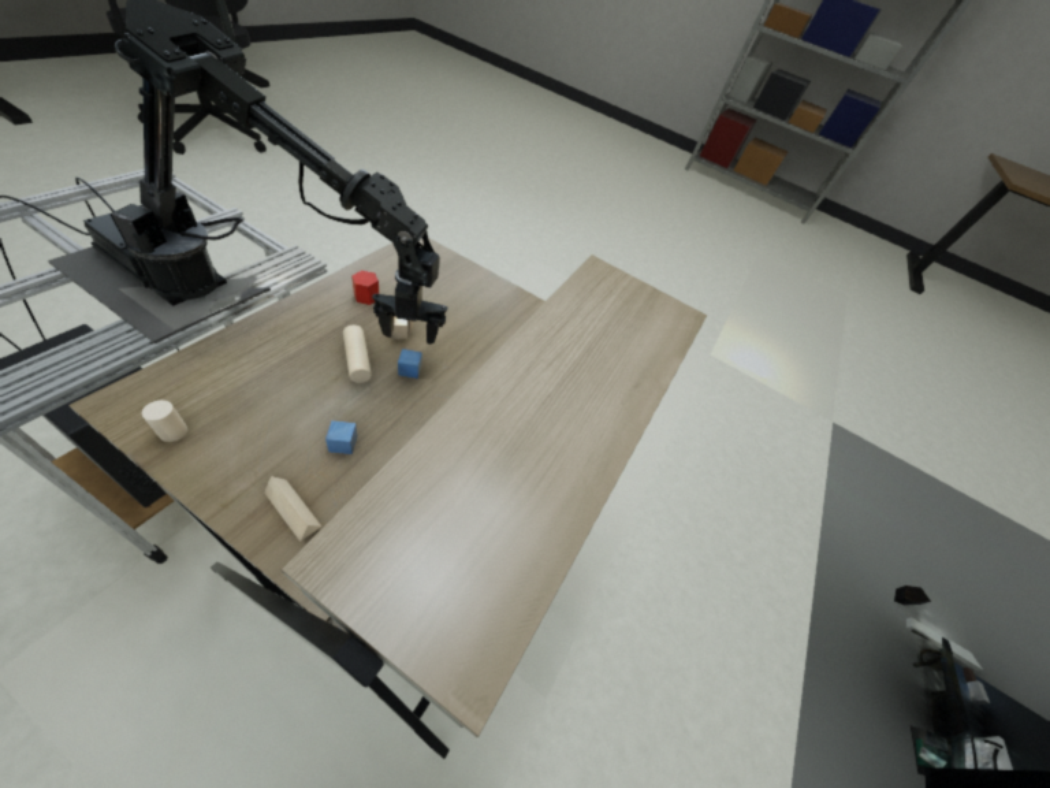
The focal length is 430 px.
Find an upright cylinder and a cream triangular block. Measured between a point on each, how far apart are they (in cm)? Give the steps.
Upright cylinder: at (170, 419), depth ≈ 50.7 cm
Cream triangular block: at (290, 509), depth ≈ 49.1 cm
Offset across the image ≈ 18.2 cm
Depth offset = 50.7 - 49.1 = 1.6 cm
Straight-line distance = sqrt(offset across the image^2 + depth offset^2) = sqrt(18.2^2 + 1.6^2) = 18.3 cm
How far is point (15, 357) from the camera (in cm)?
81.8
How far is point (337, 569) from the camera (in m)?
0.351
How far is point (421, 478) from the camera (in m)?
0.417
